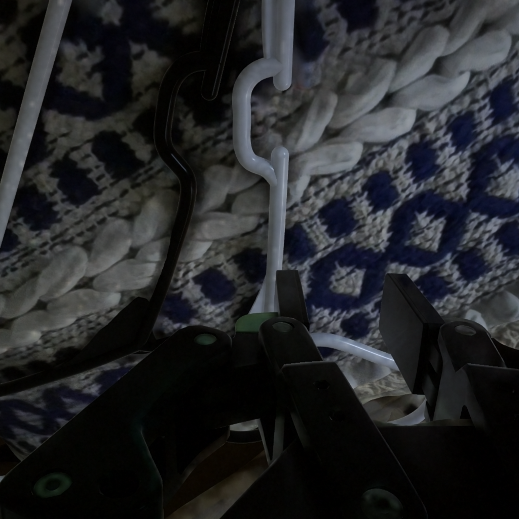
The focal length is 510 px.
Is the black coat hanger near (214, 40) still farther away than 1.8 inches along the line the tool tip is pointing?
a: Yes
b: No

b

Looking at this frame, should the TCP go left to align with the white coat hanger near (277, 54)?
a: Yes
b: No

a

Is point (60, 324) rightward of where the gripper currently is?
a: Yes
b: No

b

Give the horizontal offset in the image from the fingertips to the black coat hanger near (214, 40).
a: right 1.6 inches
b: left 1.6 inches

b

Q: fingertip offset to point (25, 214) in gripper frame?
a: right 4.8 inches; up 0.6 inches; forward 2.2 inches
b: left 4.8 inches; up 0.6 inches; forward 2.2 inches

b

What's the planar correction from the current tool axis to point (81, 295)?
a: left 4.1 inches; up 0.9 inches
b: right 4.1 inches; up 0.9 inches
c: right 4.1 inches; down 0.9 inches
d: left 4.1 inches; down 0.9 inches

d

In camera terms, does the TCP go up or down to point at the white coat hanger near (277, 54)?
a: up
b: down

a

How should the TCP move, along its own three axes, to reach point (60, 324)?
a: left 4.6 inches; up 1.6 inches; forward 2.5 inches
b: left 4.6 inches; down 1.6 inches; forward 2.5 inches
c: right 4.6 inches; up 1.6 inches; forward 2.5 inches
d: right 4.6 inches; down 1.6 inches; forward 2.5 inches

b

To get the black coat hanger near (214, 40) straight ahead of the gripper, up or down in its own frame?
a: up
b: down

a

